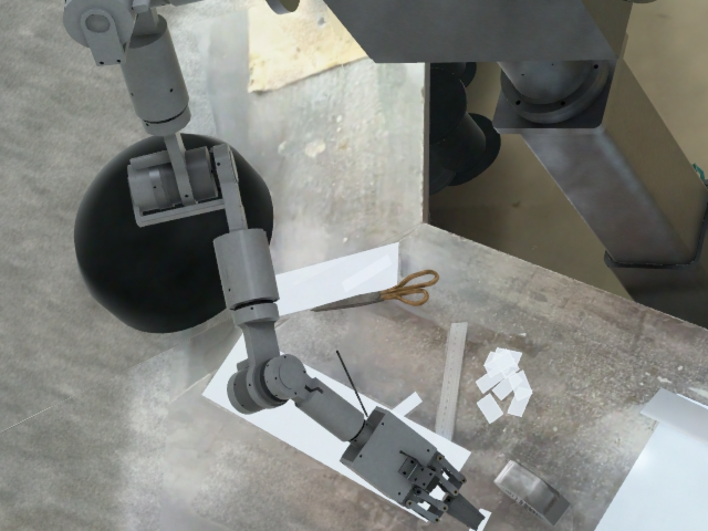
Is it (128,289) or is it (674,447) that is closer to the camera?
(674,447)

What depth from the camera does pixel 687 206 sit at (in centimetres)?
282.7

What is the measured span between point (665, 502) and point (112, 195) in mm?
1047

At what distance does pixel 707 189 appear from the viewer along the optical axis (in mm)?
2892

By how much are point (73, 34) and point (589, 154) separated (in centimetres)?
65.9

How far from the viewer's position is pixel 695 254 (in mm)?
2858

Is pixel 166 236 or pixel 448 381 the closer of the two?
pixel 448 381

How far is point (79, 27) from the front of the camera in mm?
2474

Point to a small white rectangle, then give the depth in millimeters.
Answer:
[488,410], 2970 millimeters

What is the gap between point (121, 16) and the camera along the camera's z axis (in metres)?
2.46

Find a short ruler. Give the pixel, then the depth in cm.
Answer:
[443,418], 299.6 cm

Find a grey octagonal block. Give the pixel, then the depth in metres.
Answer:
[514, 480], 2.787 metres

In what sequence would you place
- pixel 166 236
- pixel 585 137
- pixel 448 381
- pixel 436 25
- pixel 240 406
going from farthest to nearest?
pixel 166 236 → pixel 448 381 → pixel 240 406 → pixel 585 137 → pixel 436 25

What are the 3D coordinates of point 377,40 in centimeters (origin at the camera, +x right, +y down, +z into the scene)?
(2.8, -26.6, 247.9)

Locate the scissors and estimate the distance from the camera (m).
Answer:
(363, 300), 3.153 m

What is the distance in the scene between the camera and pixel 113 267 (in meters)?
3.25

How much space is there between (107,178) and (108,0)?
0.92 meters

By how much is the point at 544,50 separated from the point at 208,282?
97.6 centimetres

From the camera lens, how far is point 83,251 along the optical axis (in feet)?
10.85

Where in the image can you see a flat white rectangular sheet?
(323, 285)

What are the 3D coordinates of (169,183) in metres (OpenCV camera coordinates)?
(-0.244, -0.109, 2.783)

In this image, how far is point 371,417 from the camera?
2804 millimetres
